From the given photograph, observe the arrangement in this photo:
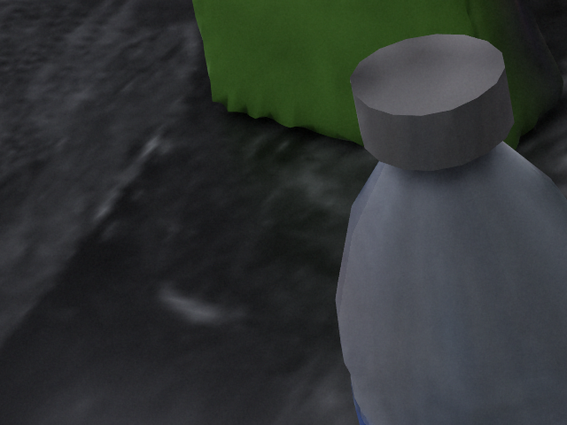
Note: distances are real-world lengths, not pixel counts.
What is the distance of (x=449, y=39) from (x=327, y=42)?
0.356m

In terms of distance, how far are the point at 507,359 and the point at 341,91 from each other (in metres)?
0.369

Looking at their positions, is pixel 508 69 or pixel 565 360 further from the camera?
pixel 508 69

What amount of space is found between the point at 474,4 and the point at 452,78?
0.322 m

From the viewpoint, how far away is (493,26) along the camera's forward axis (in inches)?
29.89

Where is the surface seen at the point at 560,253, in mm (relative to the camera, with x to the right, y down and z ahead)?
(57, 9, 441)

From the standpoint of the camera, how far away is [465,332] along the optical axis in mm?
438

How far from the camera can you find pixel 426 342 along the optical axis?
44.2cm

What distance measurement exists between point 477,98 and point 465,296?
0.140 feet

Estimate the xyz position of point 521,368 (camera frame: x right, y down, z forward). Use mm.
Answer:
(49, 32, 441)

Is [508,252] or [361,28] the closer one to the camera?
[508,252]

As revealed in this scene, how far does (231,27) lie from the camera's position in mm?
827

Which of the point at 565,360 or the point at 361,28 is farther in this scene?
the point at 361,28

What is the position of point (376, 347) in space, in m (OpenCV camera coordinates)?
(0.020, 0.029, 0.451)

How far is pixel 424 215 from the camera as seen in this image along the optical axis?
43.4 cm

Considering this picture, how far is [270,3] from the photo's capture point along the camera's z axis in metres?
0.807

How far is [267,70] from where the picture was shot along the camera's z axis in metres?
0.825

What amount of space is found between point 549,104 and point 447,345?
368 millimetres

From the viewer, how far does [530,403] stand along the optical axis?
44.6 cm

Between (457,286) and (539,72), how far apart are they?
367mm

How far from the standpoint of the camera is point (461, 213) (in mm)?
432
